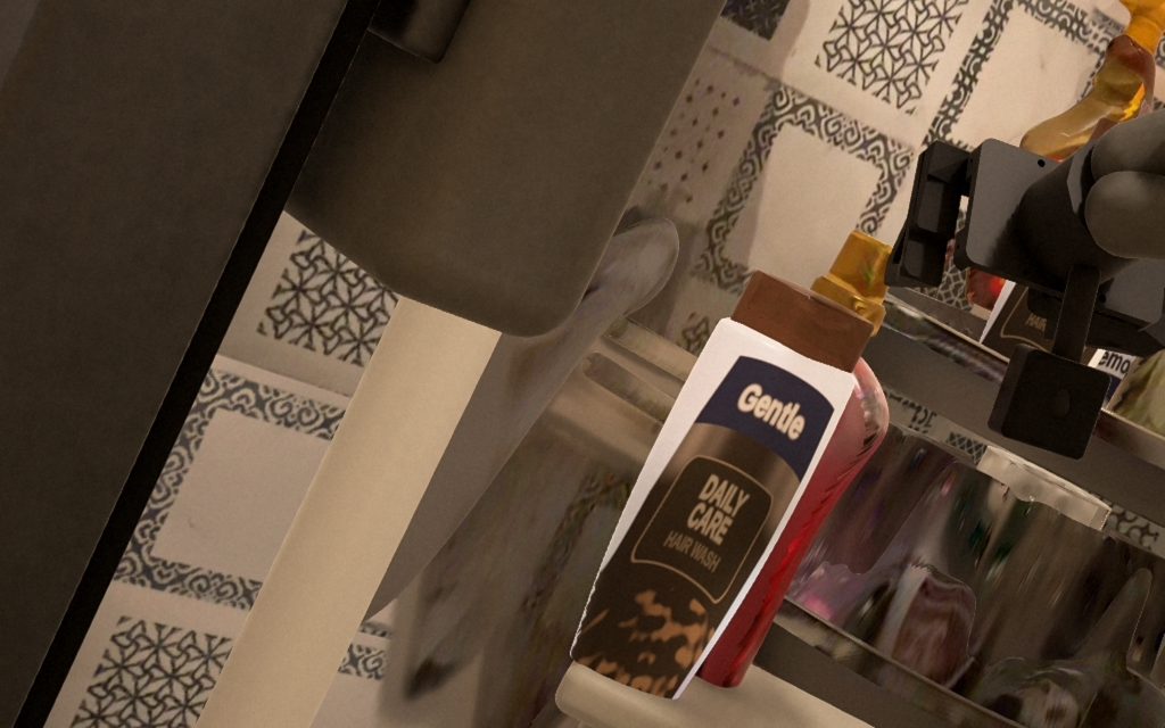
What is the longest measurement of the white bottle at (x=711, y=478)? Answer in millimetres. Tell me briefly.
=> It's about 219 mm long.
How wide must the gripper open to fit around the white bottle at (x=711, y=478)? Answer in millimetres. Tell me briefly.
=> I'd say 80 mm.
Camera-to-white bottle at (x=711, y=478) range? Answer in millimetres. Tell me briefly.
=> 1010 mm.
